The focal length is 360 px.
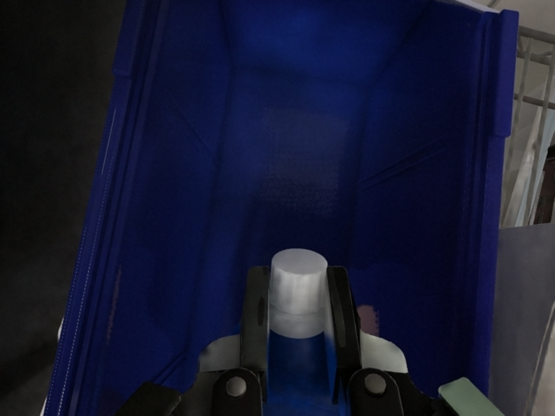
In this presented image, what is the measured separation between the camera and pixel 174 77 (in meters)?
0.15

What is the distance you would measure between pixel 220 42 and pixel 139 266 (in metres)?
0.14

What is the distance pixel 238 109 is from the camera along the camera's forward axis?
0.824ft

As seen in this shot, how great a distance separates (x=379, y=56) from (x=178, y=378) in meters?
0.23

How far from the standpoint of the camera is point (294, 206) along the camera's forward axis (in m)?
0.24

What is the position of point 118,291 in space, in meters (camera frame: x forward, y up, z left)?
(0.122, -0.028, 0.054)

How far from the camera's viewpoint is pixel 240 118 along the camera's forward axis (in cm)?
25.0

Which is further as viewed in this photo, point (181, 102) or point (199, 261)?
point (199, 261)

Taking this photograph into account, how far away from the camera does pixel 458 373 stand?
0.12m

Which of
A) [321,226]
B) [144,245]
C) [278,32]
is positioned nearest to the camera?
[144,245]

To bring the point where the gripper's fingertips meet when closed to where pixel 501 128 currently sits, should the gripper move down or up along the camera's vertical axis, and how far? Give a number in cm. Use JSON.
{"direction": "up", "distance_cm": 5.4}

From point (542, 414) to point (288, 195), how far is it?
169 millimetres

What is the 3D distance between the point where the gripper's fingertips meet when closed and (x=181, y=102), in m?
0.09

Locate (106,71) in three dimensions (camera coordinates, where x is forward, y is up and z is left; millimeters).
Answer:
(187, 71, 89)

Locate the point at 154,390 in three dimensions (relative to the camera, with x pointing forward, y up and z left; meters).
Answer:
(0.086, -0.044, 0.029)

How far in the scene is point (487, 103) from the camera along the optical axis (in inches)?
4.98

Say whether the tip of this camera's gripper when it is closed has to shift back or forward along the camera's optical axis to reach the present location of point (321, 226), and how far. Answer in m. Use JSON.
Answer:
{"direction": "forward", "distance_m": 0.114}

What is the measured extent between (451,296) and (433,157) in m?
0.06

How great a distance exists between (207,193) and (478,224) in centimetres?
15.5

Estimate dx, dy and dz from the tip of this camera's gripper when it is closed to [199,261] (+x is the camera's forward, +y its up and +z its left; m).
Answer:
(0.102, -0.007, 0.057)

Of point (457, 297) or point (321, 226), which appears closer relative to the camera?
point (457, 297)

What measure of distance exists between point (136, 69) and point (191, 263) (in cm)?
12.3

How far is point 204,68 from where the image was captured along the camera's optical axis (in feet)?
0.61

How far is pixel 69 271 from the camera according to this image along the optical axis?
0.22 meters

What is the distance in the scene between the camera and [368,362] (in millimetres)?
97

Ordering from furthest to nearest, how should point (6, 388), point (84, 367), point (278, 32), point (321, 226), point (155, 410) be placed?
point (321, 226) > point (278, 32) > point (6, 388) > point (84, 367) > point (155, 410)

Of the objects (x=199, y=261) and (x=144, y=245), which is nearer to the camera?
(x=144, y=245)
